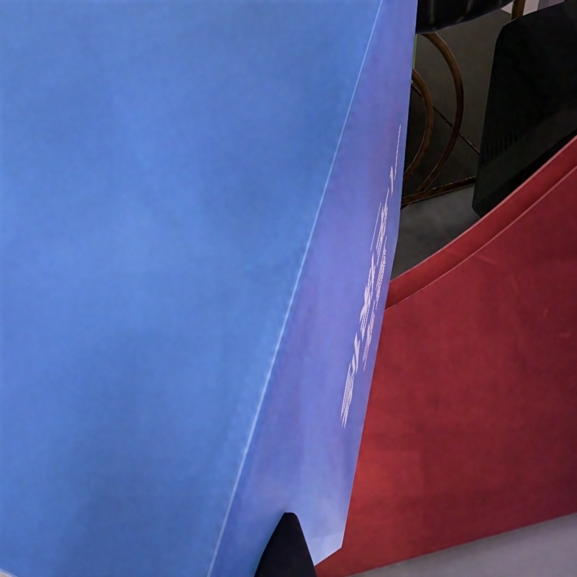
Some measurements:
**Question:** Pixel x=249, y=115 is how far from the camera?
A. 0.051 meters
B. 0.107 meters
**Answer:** B

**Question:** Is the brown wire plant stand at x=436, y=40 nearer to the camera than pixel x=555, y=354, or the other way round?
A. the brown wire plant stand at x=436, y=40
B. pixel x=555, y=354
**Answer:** B

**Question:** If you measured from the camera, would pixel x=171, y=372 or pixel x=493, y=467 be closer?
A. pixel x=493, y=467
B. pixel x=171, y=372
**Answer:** B

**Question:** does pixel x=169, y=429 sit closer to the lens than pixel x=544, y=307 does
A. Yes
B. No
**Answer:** A

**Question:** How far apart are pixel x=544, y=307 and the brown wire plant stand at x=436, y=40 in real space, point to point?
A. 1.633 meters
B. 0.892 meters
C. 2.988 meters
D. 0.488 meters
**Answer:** D

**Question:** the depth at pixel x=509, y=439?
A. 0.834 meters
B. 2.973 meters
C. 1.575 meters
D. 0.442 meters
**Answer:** D

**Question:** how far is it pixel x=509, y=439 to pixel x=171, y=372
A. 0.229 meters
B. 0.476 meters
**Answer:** B

